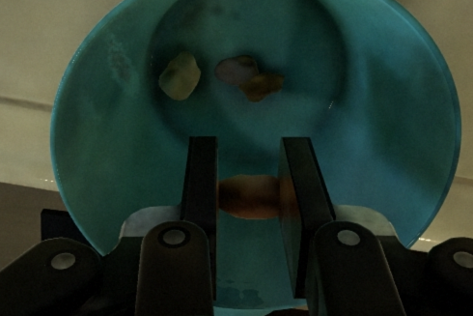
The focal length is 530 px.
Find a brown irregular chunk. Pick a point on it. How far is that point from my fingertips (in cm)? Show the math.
Where the fingertips would meet: at (249, 167), depth ≈ 13.9 cm
Brown irregular chunk: at (264, 82), depth ≈ 17.2 cm
Ahead = object depth − fingertip depth = 17.2 − 13.9 = 3.3 cm
Right of the fingertips ≈ 0.7 cm
Down from the fingertips ≈ -2.5 cm
Straight-line distance = √(ahead² + right² + down²) = √(3.3² + 0.7² + (-2.5)²) = 4.2 cm
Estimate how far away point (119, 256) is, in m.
0.097
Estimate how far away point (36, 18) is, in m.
0.175
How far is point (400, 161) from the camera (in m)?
0.146
